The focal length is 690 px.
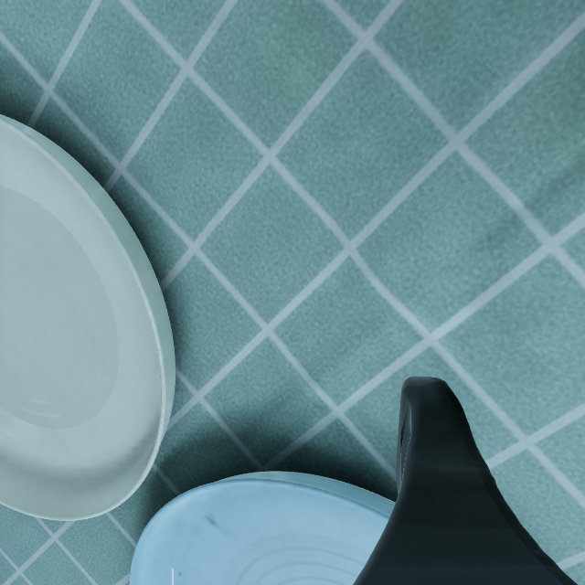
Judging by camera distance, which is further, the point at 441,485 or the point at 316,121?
the point at 316,121

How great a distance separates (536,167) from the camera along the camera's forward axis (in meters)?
0.184

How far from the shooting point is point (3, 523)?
0.366 m

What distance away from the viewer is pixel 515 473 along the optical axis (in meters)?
0.218

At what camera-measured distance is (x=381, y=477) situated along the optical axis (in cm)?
24.3

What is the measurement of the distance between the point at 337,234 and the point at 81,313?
119 millimetres

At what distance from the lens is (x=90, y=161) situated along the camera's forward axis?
25.3 cm

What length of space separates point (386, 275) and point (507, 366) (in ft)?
0.149

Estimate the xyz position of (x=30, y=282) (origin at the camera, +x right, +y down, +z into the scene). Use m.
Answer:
(-0.108, -0.004, 0.285)

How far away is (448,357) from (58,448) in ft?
0.633

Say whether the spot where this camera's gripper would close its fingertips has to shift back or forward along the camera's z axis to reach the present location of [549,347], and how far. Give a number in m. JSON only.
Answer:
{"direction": "forward", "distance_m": 0.077}

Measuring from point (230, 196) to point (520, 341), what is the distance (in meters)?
0.104

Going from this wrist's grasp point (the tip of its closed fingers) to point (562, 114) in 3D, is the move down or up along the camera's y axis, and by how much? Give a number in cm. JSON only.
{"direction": "up", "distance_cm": 6.7}

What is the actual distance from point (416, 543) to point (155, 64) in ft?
0.645

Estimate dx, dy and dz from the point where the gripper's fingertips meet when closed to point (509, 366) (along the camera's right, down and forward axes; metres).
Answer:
(0.026, 0.001, 0.085)

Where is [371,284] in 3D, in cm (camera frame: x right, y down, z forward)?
(2.5, -0.2, 21.6)

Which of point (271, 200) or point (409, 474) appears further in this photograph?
point (271, 200)

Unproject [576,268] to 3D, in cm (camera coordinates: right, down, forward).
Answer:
(7.8, -0.7, 18.8)

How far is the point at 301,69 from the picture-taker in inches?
8.05

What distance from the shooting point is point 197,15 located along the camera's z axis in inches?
8.40

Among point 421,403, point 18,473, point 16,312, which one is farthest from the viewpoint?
point 18,473

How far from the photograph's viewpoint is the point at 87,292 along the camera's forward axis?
0.272 meters

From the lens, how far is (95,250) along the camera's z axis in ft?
0.861

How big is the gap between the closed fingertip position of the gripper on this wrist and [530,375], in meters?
0.089

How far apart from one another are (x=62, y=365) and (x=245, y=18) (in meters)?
0.166

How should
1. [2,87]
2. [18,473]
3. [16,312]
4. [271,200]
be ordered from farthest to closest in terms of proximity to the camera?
[18,473] > [16,312] > [2,87] > [271,200]

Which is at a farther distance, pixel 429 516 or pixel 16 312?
pixel 16 312
